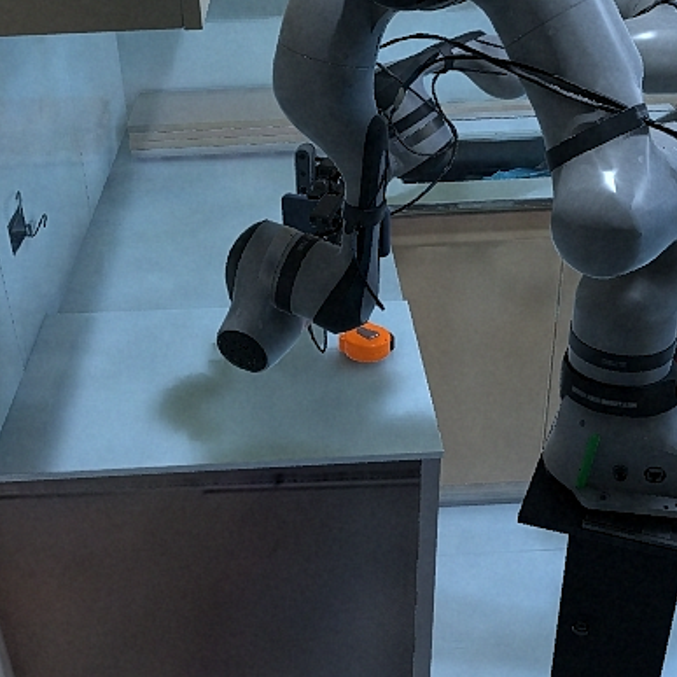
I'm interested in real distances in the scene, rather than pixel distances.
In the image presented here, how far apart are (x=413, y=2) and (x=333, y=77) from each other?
137 millimetres

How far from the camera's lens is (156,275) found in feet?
5.724

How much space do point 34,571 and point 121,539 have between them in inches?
5.15

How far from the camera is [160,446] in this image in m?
1.269

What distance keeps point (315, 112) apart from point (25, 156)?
61.8cm

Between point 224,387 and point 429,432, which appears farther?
point 224,387

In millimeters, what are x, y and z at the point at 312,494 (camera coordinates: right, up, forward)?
(-34, -201, 1283)

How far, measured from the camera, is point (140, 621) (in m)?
1.378

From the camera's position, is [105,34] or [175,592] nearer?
[175,592]

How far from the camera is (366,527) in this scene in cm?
131.8

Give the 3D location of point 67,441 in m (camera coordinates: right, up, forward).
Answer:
(-0.350, -0.133, 1.283)

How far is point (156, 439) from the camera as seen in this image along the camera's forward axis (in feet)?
4.207

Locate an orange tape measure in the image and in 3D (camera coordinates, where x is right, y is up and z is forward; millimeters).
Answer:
(366, 348), at (39, -15, 1416)

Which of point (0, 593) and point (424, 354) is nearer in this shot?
point (0, 593)

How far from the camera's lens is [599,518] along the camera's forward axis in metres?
1.122

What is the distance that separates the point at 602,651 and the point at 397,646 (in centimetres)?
30.8

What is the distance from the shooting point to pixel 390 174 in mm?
1660

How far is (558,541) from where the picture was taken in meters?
2.359
